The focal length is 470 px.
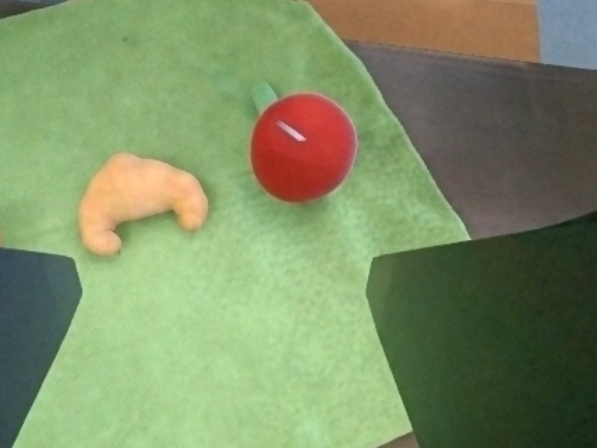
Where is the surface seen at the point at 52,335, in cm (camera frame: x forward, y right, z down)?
(9.6, -5.2, 2.4)

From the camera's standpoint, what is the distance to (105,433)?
0.200 meters

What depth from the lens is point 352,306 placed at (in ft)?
0.762

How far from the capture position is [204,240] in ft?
0.772

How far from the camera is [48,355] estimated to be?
0.308 ft

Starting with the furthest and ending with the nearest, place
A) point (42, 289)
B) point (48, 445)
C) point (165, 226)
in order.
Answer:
point (165, 226) → point (48, 445) → point (42, 289)

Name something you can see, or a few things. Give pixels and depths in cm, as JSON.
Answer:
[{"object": "croissant", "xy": [124, 197], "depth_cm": 21.3}, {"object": "red toy tomato", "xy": [288, 143], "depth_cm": 20.5}]

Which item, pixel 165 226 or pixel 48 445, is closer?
pixel 48 445

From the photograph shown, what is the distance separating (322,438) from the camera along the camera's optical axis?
8.27 inches

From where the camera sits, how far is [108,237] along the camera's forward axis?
21.8 cm

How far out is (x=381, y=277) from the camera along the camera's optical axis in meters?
0.107

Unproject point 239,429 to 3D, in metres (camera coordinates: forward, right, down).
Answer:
(0.207, -0.026, 0.090)

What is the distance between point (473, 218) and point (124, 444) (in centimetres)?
20.2

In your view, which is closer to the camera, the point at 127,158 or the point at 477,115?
the point at 127,158

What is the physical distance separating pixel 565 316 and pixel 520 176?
24.0cm

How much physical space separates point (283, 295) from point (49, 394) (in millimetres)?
116

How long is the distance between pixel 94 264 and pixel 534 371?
0.210m

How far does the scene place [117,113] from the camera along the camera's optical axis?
253mm
